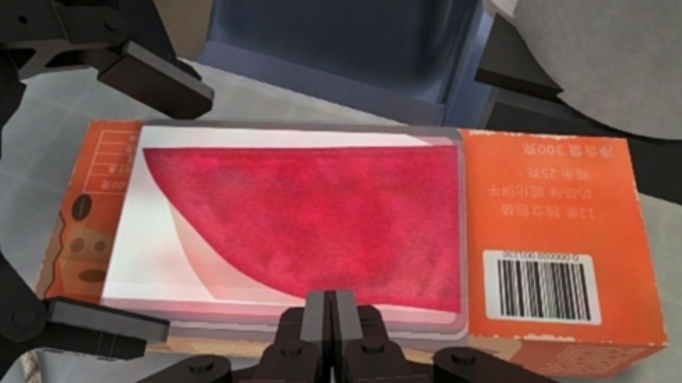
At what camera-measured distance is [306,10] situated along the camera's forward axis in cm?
45.6

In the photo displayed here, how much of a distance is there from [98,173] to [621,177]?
20.9 cm

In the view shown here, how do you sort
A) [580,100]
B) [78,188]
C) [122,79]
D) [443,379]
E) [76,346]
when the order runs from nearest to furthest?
1. [443,379]
2. [76,346]
3. [122,79]
4. [78,188]
5. [580,100]

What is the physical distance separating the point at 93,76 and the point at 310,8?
0.209 m

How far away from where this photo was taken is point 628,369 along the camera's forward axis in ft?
0.728

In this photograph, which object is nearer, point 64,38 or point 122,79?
point 64,38

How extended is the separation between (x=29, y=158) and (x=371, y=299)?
0.215m

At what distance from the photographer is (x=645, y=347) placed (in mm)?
179

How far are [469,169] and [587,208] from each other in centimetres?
4.6

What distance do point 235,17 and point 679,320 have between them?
43.0 centimetres

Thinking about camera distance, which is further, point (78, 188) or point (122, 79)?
point (78, 188)

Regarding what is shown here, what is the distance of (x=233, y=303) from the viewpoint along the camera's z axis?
0.558ft

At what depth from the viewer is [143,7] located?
1.783 feet

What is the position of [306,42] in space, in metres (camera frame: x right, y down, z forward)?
(-0.032, -0.139, 0.490)

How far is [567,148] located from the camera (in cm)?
21.4

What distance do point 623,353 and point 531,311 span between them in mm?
38

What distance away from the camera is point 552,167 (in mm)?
210

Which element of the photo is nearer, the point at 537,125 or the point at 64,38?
the point at 64,38

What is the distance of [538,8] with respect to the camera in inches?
11.15

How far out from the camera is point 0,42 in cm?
14.0

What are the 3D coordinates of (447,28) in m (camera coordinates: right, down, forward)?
(0.093, -0.143, 0.464)

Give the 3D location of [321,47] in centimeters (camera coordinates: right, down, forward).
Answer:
(-1.8, -13.3, 48.8)

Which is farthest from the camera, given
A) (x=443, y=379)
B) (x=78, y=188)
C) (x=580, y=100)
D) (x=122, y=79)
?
(x=580, y=100)
